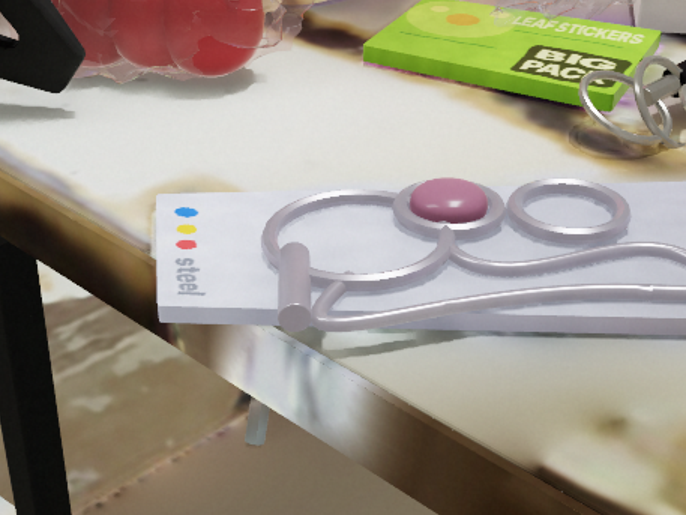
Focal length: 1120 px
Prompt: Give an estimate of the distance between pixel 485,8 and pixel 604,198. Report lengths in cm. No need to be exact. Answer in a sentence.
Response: That's roughly 13 centimeters.

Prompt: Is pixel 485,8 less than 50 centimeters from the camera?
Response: yes

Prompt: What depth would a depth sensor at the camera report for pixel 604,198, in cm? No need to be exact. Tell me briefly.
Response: Maybe 24 centimeters.

